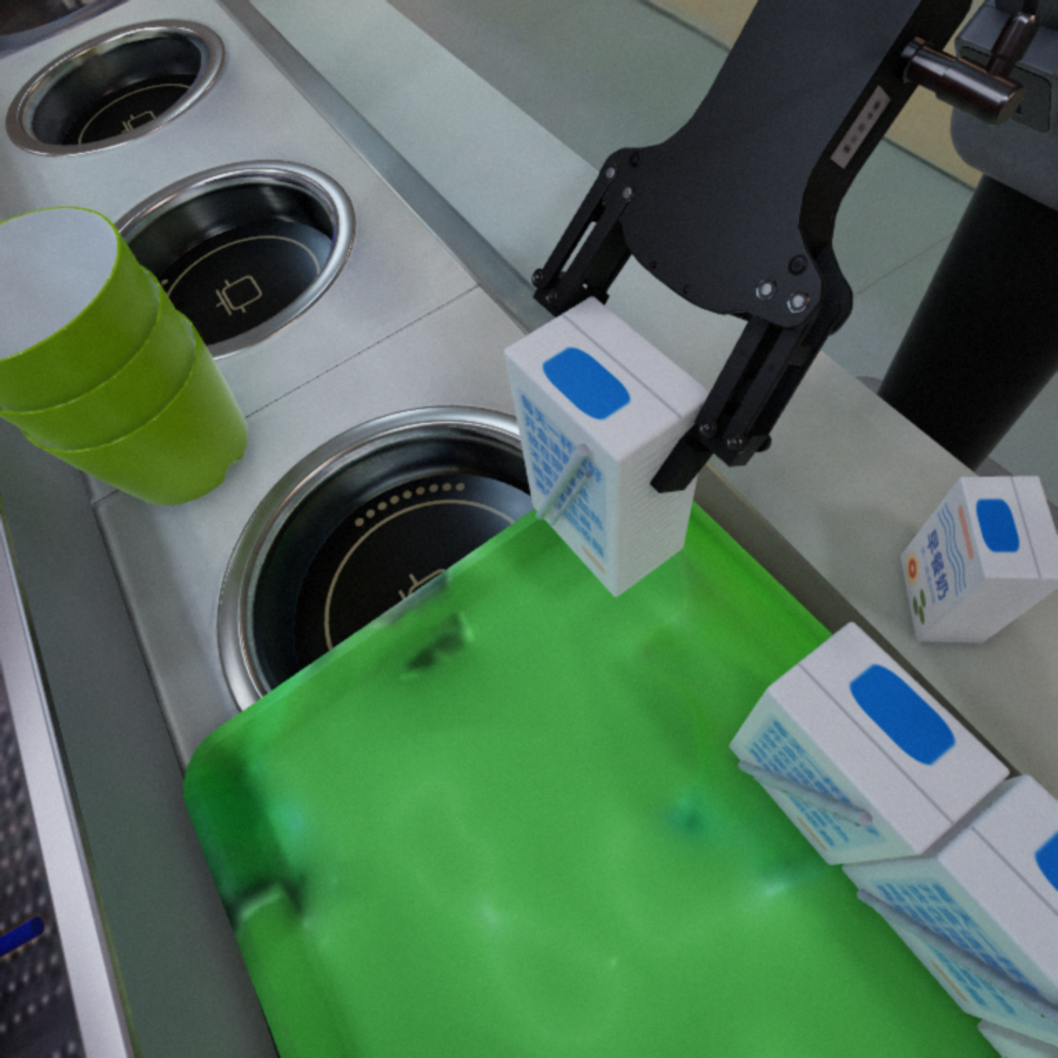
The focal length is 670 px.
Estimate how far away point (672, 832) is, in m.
0.30
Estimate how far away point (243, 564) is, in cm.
40.0
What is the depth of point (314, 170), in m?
0.58
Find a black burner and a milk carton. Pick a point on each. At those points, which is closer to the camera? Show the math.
Black burner: pixel (77, 77), depth ≈ 75.1 cm
Milk carton: pixel (588, 383), depth ≈ 22.0 cm
Compare the depths: 22.0 < 75.1
Closer to the camera: milk carton
